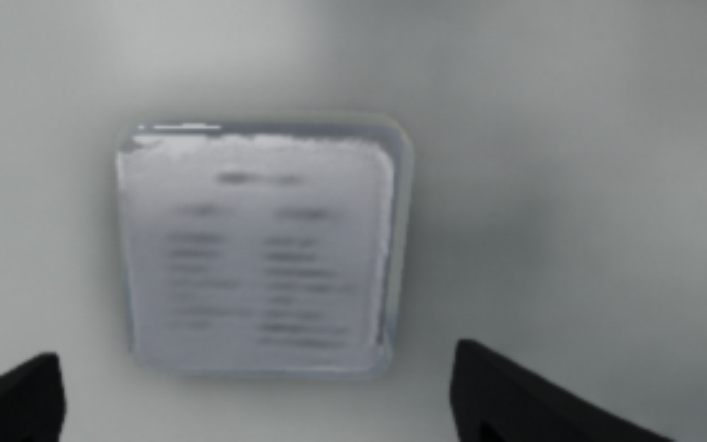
What's the front-to-back distance from the spot at column 314, row 152 to the spot at column 258, row 384, relative to the camera? Reply in plain English.
Answer: Around 4.9 cm deeper.
Tell me the distance from the viewpoint to the clear case located at column 402, row 150. Reply in plain English.
Answer: That's 13.6 cm.
How far is the clear case located at column 402, row 150 to the white printed card located at column 232, row 242? Reply in plain English.
Answer: Close to 4.6 cm.
distance from the spot at column 543, row 273 to the spot at column 278, row 430? Reply in plain English.
Answer: Around 9.5 cm.
Looking at this photo, what's the depth of the white printed card located at column 232, row 242? Reply in plain English.
Answer: The camera is 13.7 cm from the white printed card located at column 232, row 242.
the depth at the spot at column 278, row 430? Reply in plain English.
Answer: Around 18.7 cm.
